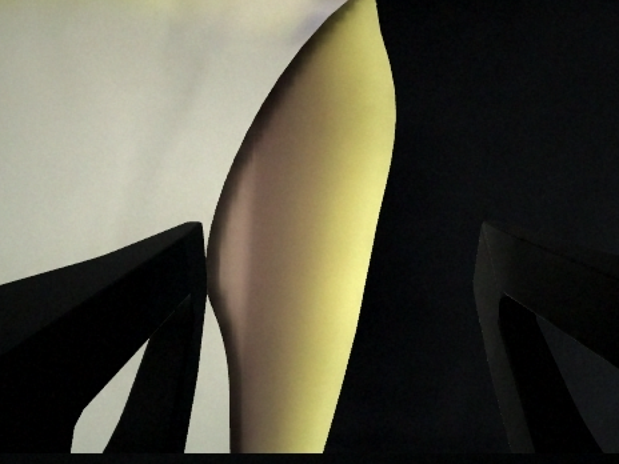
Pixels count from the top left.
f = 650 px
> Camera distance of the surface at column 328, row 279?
18.0 centimeters
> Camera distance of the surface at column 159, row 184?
15.0 centimeters
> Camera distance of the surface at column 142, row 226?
15.9 centimeters
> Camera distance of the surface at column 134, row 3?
12.0 centimeters
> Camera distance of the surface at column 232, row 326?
19.2 centimeters
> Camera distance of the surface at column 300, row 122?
14.4 centimeters
